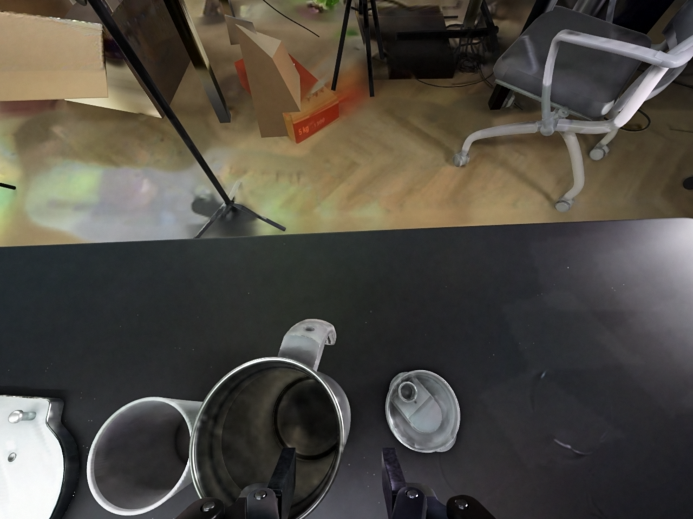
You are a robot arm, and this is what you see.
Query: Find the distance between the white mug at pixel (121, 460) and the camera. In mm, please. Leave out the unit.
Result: 286
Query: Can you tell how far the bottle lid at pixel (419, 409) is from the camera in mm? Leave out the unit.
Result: 375
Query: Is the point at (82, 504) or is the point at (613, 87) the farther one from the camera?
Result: point at (613, 87)
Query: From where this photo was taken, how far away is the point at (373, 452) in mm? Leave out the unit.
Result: 366
